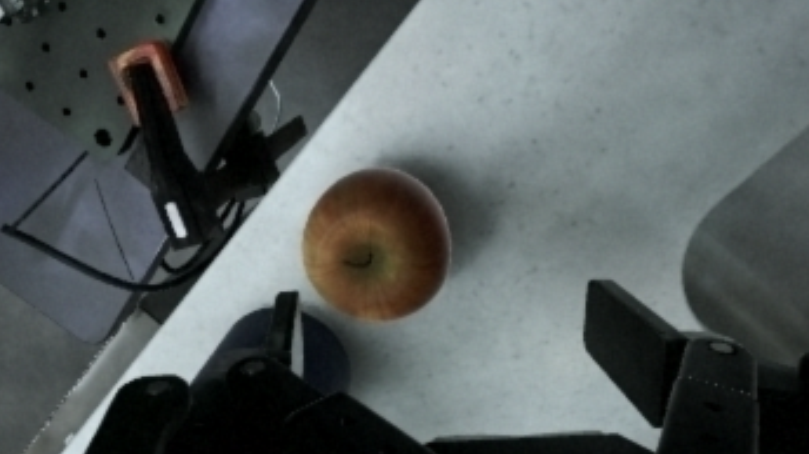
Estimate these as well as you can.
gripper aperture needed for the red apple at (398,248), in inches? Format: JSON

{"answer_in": 2.3}

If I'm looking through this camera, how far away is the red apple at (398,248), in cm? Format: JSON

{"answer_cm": 21.4}

